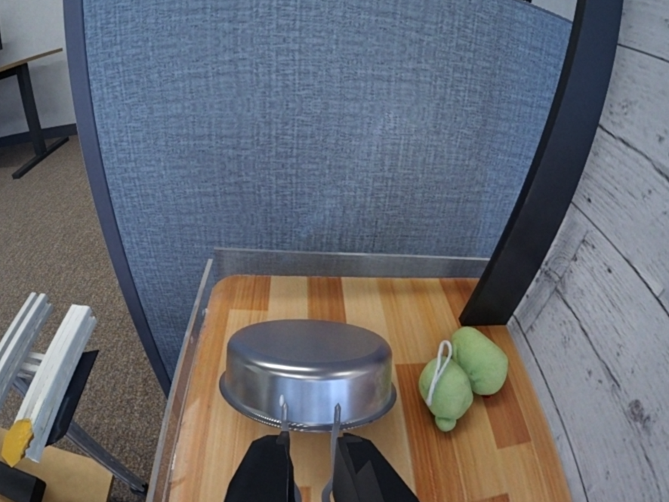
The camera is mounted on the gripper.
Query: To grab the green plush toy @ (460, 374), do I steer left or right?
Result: right
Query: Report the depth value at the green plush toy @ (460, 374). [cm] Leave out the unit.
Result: 18.1
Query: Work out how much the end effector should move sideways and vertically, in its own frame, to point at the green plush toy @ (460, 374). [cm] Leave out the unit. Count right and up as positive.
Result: 9.3, -1.9
